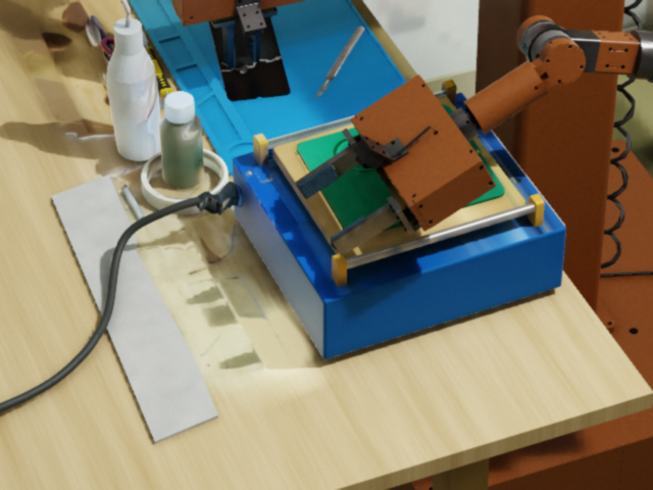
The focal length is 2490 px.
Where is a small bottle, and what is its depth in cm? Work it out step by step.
Position in the image: (176, 173)
Opposite edges: (161, 152), (202, 150)
Size in the image = √((202 - 161)² + (152 - 150)²) = 41 px
True size ≈ 4.8 cm
Distance = focal length × true size / size in the image = 2490 × 4.8 / 41 = 291.5 cm
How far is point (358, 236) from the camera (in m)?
2.553
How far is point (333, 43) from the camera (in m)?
3.084
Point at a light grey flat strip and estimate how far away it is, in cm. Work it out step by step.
Position in the image: (145, 364)
Opposite edges: (116, 351), (177, 325)
Size in the image = √((177 - 116)² + (351 - 325)²) = 66 px
True size ≈ 7.4 cm
Distance = focal length × true size / size in the image = 2490 × 7.4 / 66 = 279.2 cm
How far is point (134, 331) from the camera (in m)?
2.705
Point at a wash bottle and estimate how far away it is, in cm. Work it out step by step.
Position in the image: (144, 134)
Opposite edges: (110, 105), (159, 100)
Size in the image = √((159 - 110)² + (105 - 100)²) = 49 px
True size ≈ 5.7 cm
Distance = focal length × true size / size in the image = 2490 × 5.7 / 49 = 289.7 cm
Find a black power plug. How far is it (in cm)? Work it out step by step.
Position in the image: (237, 199)
Opposite edges: (198, 208), (241, 191)
Size in the image = √((241 - 198)² + (208 - 191)²) = 46 px
True size ≈ 5.1 cm
Distance = focal length × true size / size in the image = 2490 × 5.1 / 46 = 276.1 cm
